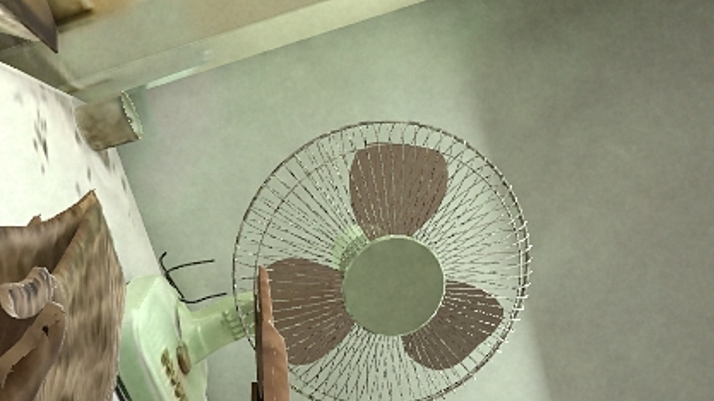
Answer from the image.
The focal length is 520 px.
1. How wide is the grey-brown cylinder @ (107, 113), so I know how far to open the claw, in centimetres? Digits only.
7.7
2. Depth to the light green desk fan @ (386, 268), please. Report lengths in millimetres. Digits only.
681
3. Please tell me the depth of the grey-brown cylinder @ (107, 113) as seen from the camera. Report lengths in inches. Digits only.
33.0
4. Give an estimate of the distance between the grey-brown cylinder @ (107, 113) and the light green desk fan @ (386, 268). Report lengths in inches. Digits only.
20.3
